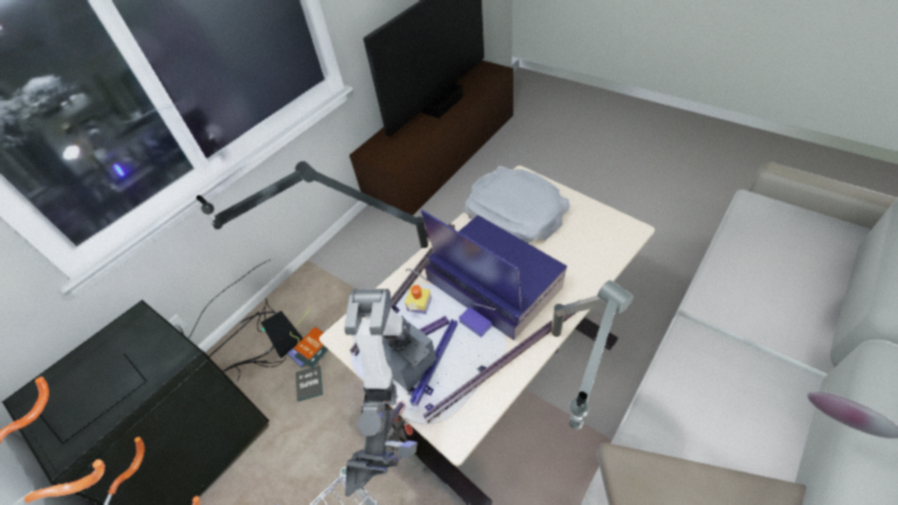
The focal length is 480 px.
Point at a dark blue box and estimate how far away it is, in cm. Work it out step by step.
Position in the image: (482, 242)
Edges: (425, 227), (544, 295)
Size in the image = sqrt((544 - 425)**2 + (295 - 227)**2) = 137 px
True size ~ 46.8 cm
Distance = focal length * true size / size in the image = 480 * 46.8 / 137 = 164.0 cm
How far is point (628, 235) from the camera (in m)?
1.936
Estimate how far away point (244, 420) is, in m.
2.299
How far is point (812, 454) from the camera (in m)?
1.553
